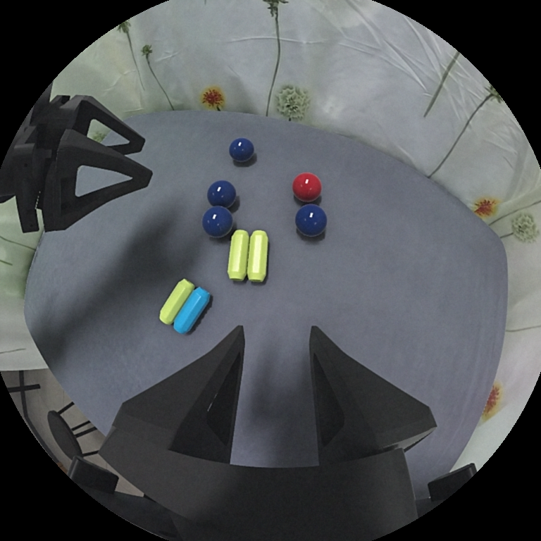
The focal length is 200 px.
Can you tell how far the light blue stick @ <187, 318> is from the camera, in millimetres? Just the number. 181
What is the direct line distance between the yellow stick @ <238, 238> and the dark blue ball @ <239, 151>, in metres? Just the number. 0.120
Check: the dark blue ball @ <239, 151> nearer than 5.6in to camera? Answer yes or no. No
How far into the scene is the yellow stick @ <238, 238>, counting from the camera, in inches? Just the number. 7.8
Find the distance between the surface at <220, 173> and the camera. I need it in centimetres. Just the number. 24.2
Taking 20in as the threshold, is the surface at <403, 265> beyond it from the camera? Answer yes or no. No
